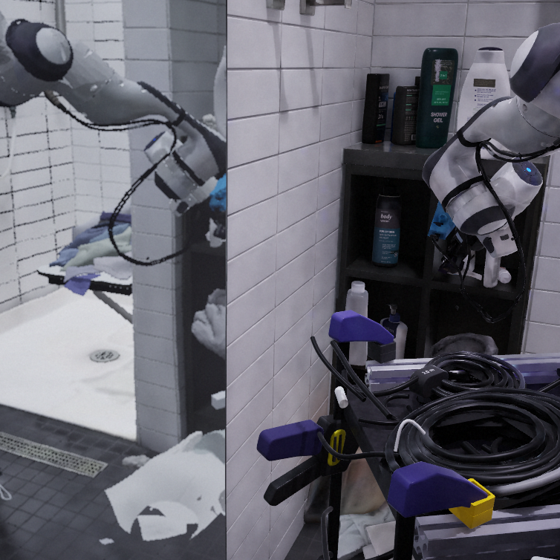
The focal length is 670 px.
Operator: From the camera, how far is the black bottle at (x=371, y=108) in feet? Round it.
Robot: Around 5 ft.
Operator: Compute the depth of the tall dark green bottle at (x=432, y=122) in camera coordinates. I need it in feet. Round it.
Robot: Its depth is about 5 ft.
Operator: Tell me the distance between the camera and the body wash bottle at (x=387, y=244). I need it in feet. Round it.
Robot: Roughly 5 ft.
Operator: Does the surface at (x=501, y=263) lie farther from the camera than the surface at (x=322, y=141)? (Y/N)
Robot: Y
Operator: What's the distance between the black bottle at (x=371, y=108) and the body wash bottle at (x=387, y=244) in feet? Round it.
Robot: About 1 ft.
